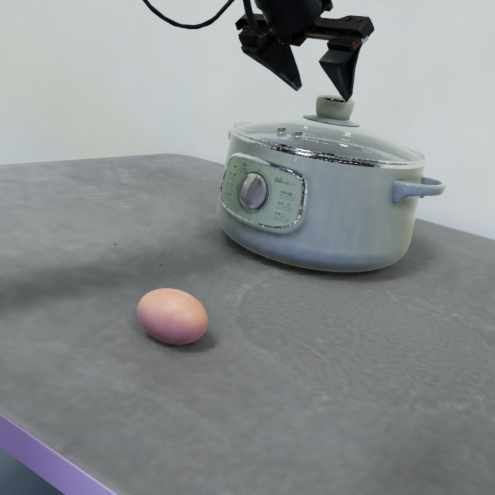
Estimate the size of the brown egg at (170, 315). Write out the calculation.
True size: about 5.7 cm
Edge pixels: (137, 304), (206, 327)
Size in the image = sqrt((206 - 137)^2 + (327 - 304)^2) = 73 px
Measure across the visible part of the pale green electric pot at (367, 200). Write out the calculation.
True size: about 22.8 cm
Edge pixels: (219, 190), (414, 223)
Size in the image = sqrt((414 - 219)^2 + (223 - 190)^2) = 198 px
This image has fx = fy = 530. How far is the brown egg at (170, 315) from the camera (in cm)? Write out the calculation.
Distance from the camera = focal length * true size / size in the image = 530 * 5.7 / 73 = 41.4 cm
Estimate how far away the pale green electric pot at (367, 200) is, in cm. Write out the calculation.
Distance from the camera = focal length * true size / size in the image = 530 * 22.8 / 198 = 61.0 cm
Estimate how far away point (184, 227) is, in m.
0.696
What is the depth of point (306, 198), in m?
0.552
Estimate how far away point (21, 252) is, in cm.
54.6
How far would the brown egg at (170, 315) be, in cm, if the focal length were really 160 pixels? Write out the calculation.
Distance from the camera = focal length * true size / size in the image = 160 * 5.7 / 73 = 12.5 cm
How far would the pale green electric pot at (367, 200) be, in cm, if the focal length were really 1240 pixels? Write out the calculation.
Distance from the camera = focal length * true size / size in the image = 1240 * 22.8 / 198 = 142.8 cm
